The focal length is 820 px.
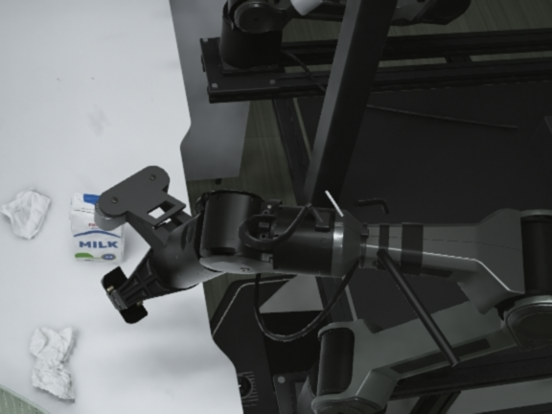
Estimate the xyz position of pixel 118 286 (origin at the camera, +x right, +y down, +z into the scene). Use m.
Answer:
(-0.153, 0.077, 0.790)

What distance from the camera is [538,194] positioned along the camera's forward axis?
128.4cm

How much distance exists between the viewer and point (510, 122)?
136.9 centimetres

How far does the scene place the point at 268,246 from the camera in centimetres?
61.7

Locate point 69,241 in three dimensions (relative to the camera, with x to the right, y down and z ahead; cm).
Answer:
(-28.4, 4.7, 111.8)

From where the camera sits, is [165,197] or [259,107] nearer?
[165,197]

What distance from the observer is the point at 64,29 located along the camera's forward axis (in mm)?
1342

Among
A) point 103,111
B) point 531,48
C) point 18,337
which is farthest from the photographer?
point 531,48

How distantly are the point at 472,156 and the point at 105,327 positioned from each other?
64.2cm

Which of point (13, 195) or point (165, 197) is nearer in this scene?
point (165, 197)

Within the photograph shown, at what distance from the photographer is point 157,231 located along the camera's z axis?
0.761 metres

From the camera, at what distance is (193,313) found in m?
1.084

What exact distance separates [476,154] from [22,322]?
0.742m

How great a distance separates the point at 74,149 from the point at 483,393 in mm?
772

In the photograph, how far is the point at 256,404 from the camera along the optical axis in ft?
5.481

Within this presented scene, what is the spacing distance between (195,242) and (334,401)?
26.3 cm

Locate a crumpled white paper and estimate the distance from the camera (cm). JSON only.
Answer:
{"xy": [53, 376], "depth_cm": 98.4}

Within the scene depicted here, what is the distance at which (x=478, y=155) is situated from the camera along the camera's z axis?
1318mm
